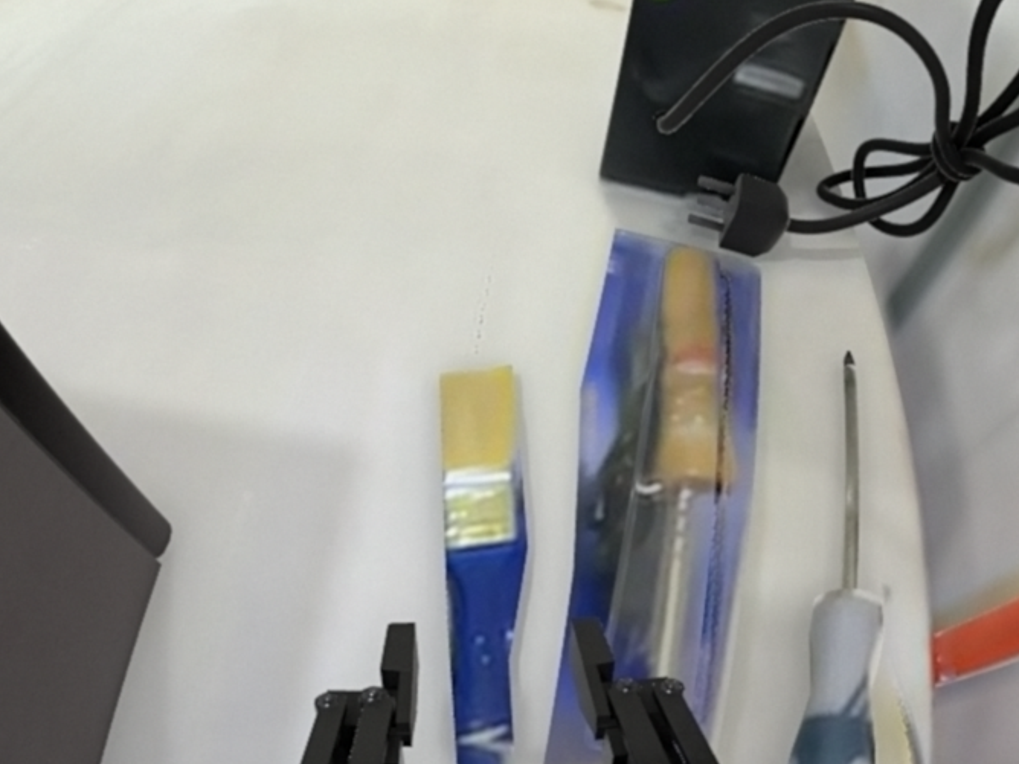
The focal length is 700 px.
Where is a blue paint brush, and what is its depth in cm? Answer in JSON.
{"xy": [485, 726], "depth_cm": 20.2}
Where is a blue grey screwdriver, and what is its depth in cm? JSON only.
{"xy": [847, 661], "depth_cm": 19.3}
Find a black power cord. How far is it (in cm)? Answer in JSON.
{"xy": [736, 58], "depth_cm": 23.9}
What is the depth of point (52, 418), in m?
0.162
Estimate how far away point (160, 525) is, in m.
0.233
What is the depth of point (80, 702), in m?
0.184
